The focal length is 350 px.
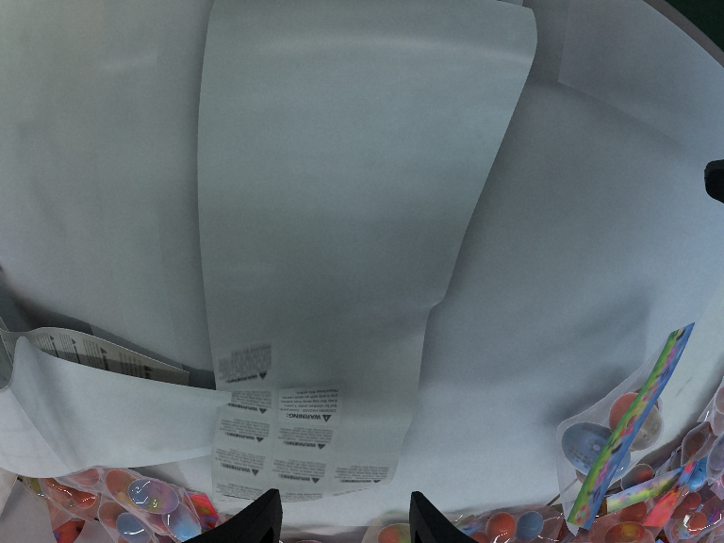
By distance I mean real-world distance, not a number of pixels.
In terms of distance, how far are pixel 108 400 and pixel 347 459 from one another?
13.1 centimetres

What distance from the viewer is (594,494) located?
9.5 centimetres

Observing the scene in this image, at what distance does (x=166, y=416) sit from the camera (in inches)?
5.87

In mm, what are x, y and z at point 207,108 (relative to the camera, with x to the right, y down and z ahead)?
(-43, -46, 83)

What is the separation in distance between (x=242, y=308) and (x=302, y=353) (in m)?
0.029

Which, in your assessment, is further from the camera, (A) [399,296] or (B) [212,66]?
(A) [399,296]

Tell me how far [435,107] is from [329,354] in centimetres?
9.6

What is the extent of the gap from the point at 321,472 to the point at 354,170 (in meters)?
0.141

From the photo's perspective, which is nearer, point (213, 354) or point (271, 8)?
point (271, 8)

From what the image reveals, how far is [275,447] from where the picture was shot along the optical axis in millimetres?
149

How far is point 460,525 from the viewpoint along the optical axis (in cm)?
22.3

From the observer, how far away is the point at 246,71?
2.99 inches

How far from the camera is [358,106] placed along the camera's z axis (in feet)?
0.268

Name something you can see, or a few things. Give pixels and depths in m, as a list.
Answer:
- small white warning label [305, 412]: 0.140 m

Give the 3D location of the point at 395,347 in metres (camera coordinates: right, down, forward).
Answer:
(0.013, 0.030, 0.132)

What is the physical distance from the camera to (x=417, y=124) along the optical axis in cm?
8.4

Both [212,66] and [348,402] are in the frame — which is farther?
[348,402]

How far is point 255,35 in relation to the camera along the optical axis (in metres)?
0.070
